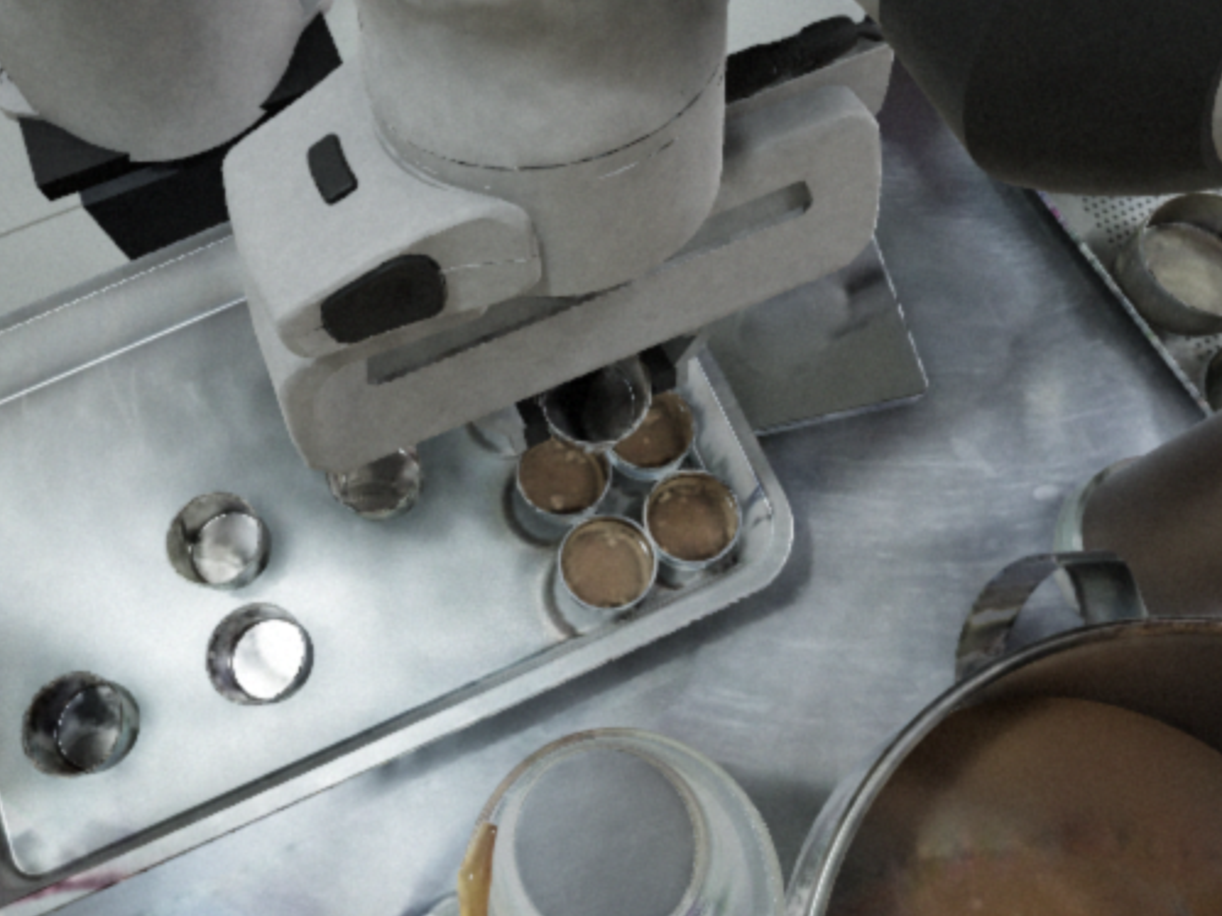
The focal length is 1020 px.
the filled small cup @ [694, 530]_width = 42 mm.
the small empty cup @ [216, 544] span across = 45 mm.
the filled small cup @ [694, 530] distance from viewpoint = 448 mm.
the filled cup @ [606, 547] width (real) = 42 mm.
